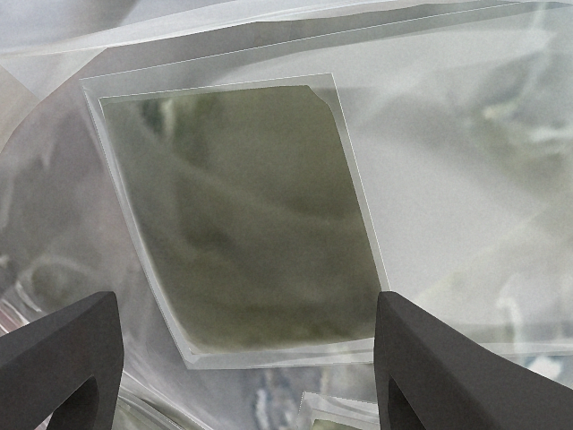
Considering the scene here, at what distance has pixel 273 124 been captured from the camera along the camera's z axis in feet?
0.324

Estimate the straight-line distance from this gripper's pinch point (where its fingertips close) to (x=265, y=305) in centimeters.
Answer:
0.5

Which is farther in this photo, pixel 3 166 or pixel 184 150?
pixel 3 166

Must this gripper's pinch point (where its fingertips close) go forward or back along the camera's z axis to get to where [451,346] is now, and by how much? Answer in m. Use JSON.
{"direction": "back", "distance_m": 0.034}

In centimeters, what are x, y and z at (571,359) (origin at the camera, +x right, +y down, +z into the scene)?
(6.1, 3.1, 13.5)

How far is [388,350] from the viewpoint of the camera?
0.305 ft

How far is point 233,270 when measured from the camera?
0.354 ft

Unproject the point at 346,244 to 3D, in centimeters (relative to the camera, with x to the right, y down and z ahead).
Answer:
(1.0, 0.5, 10.5)

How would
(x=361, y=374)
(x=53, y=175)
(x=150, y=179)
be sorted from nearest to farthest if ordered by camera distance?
1. (x=150, y=179)
2. (x=361, y=374)
3. (x=53, y=175)

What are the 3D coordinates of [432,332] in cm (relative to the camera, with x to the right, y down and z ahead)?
(1.8, 1.4, 7.8)

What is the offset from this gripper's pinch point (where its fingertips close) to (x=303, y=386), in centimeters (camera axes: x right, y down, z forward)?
(1.0, 1.8, 2.7)

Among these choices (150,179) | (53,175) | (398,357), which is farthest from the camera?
(53,175)

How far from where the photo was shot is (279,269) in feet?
0.348

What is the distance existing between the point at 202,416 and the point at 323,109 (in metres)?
0.085

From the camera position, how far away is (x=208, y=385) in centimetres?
14.2

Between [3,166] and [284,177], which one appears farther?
[3,166]

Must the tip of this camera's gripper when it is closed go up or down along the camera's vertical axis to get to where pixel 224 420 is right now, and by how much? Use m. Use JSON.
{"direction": "down", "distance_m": 0.028}

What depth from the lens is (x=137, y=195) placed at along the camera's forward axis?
0.109 metres

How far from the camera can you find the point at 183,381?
147 mm

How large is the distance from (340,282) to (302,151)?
0.024 m

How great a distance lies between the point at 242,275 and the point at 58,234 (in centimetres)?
7.4

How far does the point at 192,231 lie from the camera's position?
0.107 meters

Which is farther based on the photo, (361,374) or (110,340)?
(361,374)

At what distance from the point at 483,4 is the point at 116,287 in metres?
0.105

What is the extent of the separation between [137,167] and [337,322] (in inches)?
1.71

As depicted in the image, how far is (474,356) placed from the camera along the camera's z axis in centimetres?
6.8

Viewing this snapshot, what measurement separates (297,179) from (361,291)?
0.023 meters
